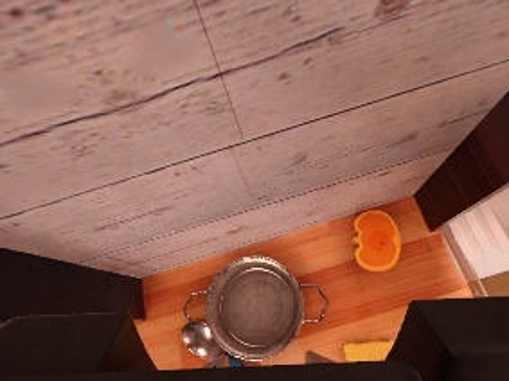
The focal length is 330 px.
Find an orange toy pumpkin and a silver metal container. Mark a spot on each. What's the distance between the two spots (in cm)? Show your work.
Orange toy pumpkin: at (378, 225), depth ~ 35.1 cm
Silver metal container: at (265, 297), depth ~ 36.5 cm
Offset across the image ~ 14.3 cm
Depth offset = 36.5 - 35.1 = 1.4 cm
Total distance = sqrt(offset across the image**2 + depth offset**2) = sqrt(14.3**2 + 1.4**2) = 14.4 cm
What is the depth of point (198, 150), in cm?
16.7
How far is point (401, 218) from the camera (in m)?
0.374
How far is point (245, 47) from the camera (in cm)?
11.4
